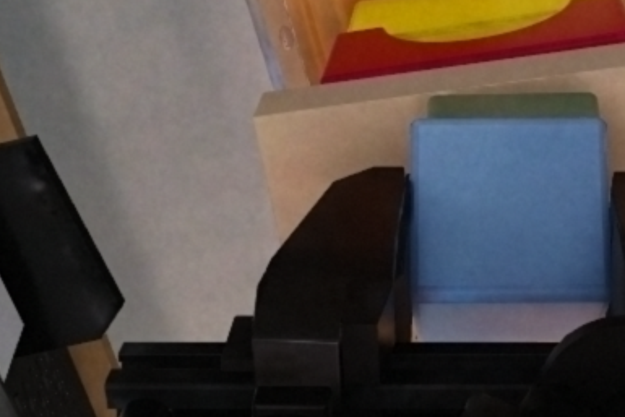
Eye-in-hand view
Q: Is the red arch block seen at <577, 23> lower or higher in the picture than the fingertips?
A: Higher.
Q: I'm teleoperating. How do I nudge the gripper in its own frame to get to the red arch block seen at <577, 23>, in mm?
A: 14 millimeters to the right, 14 millimeters up, 58 millimeters forward.
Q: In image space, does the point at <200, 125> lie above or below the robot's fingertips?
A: Above.
